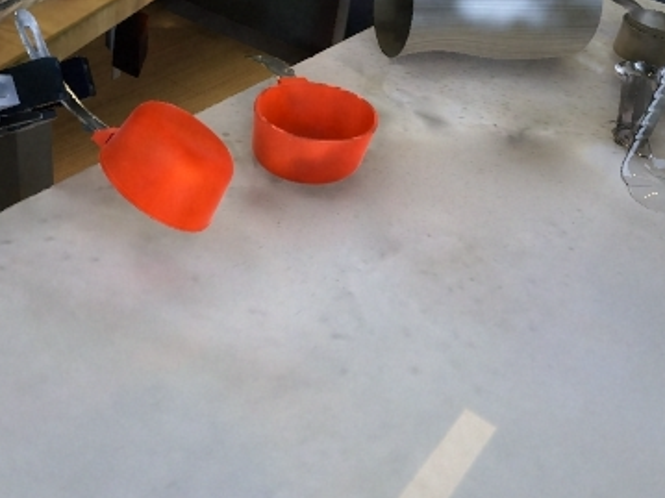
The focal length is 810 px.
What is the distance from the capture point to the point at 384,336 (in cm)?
39.1

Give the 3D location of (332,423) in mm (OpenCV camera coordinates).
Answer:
(0, 72, 346)

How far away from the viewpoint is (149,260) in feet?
1.326

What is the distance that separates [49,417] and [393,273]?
0.614ft

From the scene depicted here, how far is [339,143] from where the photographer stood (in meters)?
0.448

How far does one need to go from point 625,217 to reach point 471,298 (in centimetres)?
14.3

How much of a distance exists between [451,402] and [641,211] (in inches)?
8.74

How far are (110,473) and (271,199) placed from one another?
19.6cm

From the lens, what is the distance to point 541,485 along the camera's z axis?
34.0 cm

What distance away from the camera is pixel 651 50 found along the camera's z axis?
0.677 meters

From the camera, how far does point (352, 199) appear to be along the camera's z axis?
0.474 meters

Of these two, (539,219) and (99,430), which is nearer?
(99,430)

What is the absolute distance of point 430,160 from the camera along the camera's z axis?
52.2 centimetres

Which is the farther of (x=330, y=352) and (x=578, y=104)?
(x=578, y=104)

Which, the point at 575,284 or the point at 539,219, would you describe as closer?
the point at 575,284

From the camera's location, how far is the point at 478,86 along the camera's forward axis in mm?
616

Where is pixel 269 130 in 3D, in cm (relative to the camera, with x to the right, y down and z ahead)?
(-3.6, -6.7, 45.4)
